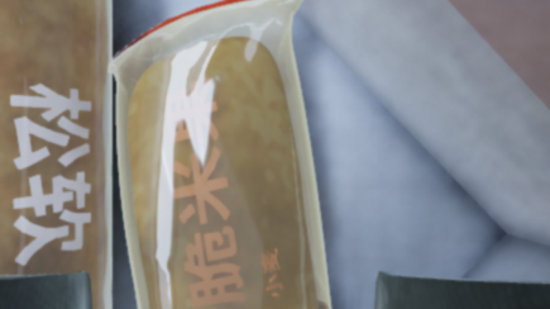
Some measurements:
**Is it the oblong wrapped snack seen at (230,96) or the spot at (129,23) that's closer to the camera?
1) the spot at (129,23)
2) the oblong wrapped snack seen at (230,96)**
2)

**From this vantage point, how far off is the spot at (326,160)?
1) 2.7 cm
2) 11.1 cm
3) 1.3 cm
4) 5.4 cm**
2)

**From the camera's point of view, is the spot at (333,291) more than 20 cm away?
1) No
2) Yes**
1)

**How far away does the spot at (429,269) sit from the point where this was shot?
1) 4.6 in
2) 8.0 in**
1)

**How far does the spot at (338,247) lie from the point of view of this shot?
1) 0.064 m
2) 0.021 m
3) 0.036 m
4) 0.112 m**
4)

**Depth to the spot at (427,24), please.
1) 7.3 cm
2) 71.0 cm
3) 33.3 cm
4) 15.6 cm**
1)

